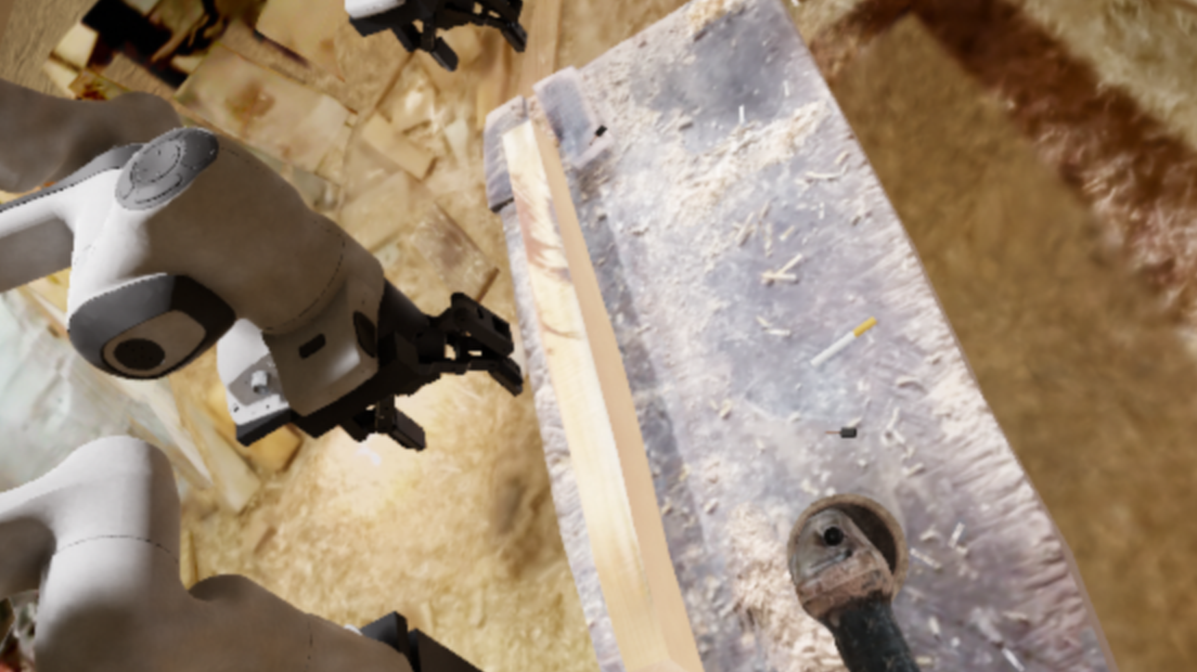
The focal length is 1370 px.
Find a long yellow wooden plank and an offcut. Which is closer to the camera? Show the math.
Long yellow wooden plank: pixel (632, 579), depth ~ 117.3 cm
Offcut: pixel (285, 105), depth ~ 254.9 cm
Comparison: 117.3 < 254.9
Closer to the camera: long yellow wooden plank
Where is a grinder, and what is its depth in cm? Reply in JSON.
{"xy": [827, 551], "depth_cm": 108.3}
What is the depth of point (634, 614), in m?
1.151
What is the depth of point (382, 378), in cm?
90.4
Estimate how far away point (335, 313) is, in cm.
90.4
